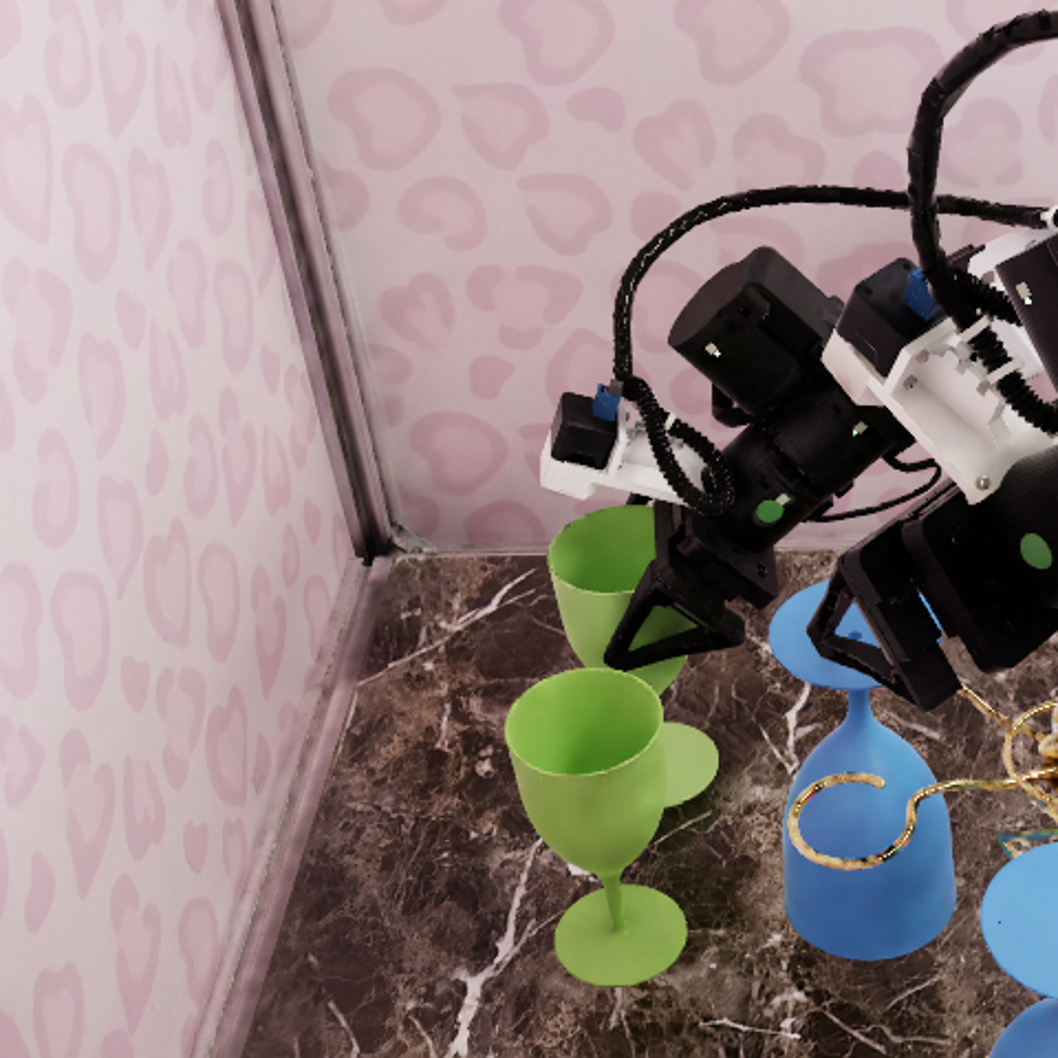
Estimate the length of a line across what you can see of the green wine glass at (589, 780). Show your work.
Real size: about 18.4 cm
Opposite edges: (577, 667), (613, 987)
Size in pixels = sqrt((613 - 577)^2 + (987 - 667)^2) = 322 px
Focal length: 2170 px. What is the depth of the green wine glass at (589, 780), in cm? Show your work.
Depth = focal length * real size / size in pixels = 2170 * 18.4 / 322 = 124.0 cm
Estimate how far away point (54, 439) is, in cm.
108.1
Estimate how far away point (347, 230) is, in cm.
144.4
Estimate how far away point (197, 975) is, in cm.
123.3
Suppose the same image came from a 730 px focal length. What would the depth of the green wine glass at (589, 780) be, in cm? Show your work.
Depth = focal length * real size / size in pixels = 730 * 18.4 / 322 = 41.7 cm
